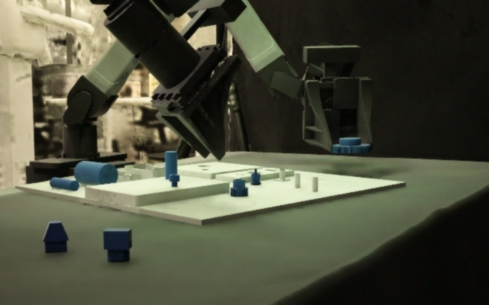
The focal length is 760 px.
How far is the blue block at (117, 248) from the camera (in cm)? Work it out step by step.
True size: about 2.8 cm
Opposite edges: (117, 228), (117, 262)
Size in pixels = 262 - 228 = 34 px
Depth = focal length * true size / size in pixels = 760 * 2.8 / 34 = 62.6 cm
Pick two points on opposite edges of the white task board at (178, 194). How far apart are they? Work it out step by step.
True size: about 43.9 cm
Opposite edges: (53, 197), (389, 189)
Size in pixels = sqrt((389 - 53)^2 + (197 - 189)^2) = 336 px
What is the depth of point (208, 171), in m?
1.12
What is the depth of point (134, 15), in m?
0.83
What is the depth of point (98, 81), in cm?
134.3
